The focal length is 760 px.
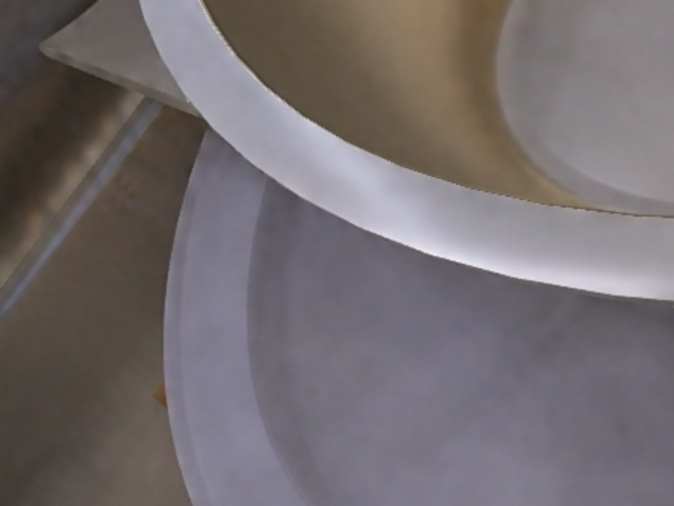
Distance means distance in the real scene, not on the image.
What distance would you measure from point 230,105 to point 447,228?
3.0 cm

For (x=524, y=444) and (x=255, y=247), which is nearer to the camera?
(x=524, y=444)

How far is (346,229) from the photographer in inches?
7.44

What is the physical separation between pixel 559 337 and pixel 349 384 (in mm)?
45

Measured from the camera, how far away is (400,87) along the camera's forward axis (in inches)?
5.74

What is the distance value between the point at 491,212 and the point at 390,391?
10.4cm

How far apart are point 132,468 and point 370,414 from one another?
0.08 m

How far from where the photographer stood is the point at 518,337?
0.17 m

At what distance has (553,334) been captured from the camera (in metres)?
0.17

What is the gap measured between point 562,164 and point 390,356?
0.182ft

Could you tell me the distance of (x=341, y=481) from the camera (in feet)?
0.52

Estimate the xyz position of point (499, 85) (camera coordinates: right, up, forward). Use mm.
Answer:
(28, 29, 153)

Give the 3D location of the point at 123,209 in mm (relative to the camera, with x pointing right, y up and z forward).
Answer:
(-69, 14, 243)

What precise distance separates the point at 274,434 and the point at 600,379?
6.7 cm

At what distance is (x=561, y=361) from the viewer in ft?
0.55

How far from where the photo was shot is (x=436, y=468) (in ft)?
0.51

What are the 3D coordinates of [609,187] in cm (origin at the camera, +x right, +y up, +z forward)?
(4.3, 1.0, 13.7)

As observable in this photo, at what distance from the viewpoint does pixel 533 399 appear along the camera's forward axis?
163 millimetres

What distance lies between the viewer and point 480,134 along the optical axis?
0.482 feet
